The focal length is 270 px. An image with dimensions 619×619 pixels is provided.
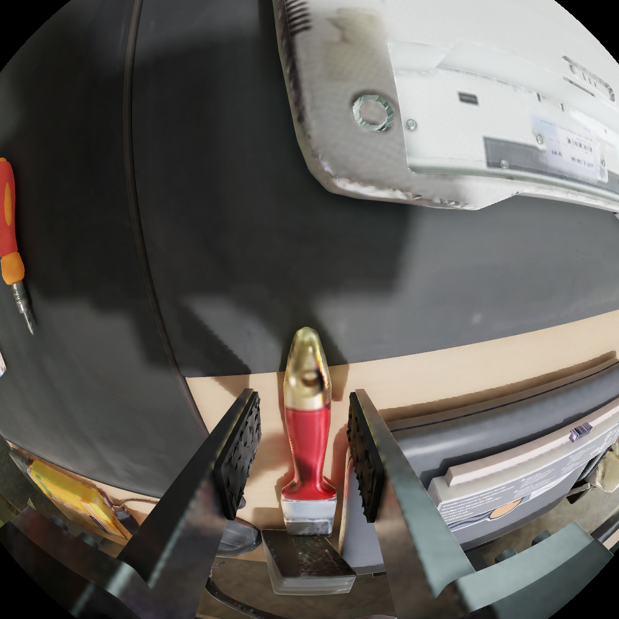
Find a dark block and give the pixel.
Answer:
[301, 571]

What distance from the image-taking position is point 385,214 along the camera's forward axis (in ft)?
0.30

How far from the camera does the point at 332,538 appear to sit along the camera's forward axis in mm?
195

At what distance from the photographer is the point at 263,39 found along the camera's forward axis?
0.07 m

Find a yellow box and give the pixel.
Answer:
[75, 498]

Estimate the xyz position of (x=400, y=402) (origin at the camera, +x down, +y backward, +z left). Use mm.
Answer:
(48, -127, -46)

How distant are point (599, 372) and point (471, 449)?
132 mm

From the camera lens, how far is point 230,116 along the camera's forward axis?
0.08 meters

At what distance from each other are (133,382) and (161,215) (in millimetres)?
91

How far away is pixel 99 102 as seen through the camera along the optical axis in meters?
0.07

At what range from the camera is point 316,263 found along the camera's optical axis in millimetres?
99

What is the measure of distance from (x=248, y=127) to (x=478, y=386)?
16.5 cm

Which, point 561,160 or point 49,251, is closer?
point 561,160

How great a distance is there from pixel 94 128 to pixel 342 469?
0.23m

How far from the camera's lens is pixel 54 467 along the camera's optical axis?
0.19 metres

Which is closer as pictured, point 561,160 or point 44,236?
point 561,160

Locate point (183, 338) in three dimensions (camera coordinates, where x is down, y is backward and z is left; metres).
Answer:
(0.013, -0.111, 0.057)

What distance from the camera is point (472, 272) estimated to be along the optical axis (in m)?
0.10

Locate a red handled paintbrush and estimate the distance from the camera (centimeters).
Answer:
(306, 354), 10.1 centimeters

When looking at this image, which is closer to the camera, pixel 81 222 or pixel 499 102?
pixel 499 102
